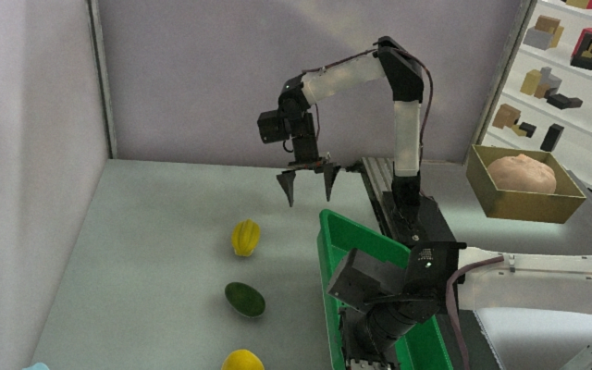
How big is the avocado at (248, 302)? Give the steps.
True size: about 9.4 cm
Endpoints: (229, 283), (261, 315)
Apparent size = sqrt((261 - 229)^2 + (315 - 283)^2) = 45 px
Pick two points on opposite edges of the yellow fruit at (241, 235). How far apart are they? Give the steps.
True size: about 6.2 cm
Endpoints: (232, 233), (258, 241)
Apparent size = sqrt((258 - 232)^2 + (241 - 233)^2) = 27 px
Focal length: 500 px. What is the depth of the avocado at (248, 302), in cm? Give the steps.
Distance from the camera = focal length * true size / apparent size = 500 * 9.4 / 45 = 104.4 cm
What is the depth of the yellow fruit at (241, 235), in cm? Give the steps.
Distance from the camera = focal length * true size / apparent size = 500 * 6.2 / 27 = 114.8 cm
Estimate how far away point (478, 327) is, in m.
1.02
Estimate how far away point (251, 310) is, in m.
0.96
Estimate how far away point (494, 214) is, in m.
1.32
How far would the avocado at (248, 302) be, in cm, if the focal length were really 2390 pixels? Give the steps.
Distance from the camera = focal length * true size / apparent size = 2390 * 9.4 / 45 = 499.2 cm
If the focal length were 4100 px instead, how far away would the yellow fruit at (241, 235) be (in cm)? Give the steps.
Distance from the camera = focal length * true size / apparent size = 4100 * 6.2 / 27 = 941.5 cm
